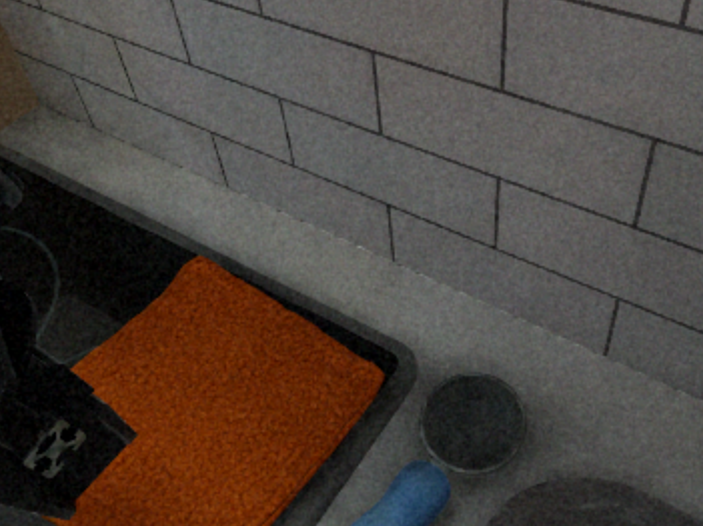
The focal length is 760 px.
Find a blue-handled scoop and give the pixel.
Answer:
(467, 415)

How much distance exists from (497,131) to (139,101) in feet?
0.661

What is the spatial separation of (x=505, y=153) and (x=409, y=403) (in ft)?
0.337

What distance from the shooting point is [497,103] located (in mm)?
237

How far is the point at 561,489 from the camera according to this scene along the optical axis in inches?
10.05

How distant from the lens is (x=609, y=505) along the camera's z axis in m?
0.250

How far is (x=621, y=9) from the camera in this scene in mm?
190

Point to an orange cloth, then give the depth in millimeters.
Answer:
(221, 449), 276 millimeters

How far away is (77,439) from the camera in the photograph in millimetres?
158

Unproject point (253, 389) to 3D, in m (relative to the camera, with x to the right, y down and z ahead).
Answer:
(-0.036, 0.046, 0.290)

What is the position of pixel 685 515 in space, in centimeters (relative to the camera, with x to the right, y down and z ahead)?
(10.8, 8.1, 24.5)

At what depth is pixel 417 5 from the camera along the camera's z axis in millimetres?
229

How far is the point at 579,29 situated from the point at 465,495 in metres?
0.159

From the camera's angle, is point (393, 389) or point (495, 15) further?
point (393, 389)

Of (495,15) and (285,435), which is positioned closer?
(495,15)

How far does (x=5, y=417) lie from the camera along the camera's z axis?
0.470 ft

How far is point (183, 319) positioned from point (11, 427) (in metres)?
0.170

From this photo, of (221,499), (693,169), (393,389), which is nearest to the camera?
(693,169)

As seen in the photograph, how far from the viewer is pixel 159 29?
32.2cm
